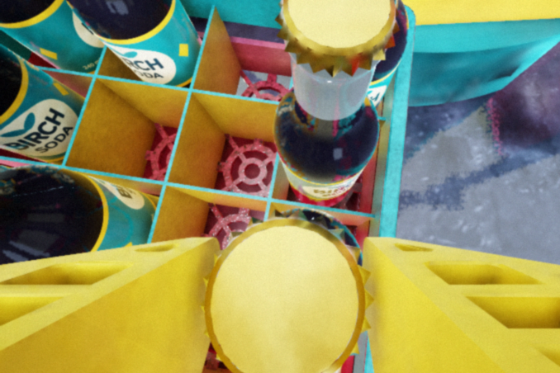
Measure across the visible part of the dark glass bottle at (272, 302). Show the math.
Physical span: about 2.7 cm
Edge pixels: (202, 309), (369, 294)
Apparent span = sqrt((369 - 202)^2 + (309 - 294)^2) = 168 px
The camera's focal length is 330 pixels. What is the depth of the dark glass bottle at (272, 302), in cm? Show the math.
Depth = focal length * physical span / apparent span = 330 * 2.7 / 168 = 5.3 cm
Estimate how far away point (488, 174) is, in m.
0.777
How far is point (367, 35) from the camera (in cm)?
7.5
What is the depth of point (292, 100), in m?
0.142
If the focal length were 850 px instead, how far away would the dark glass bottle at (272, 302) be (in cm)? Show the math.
Depth = focal length * physical span / apparent span = 850 * 2.7 / 168 = 13.7 cm
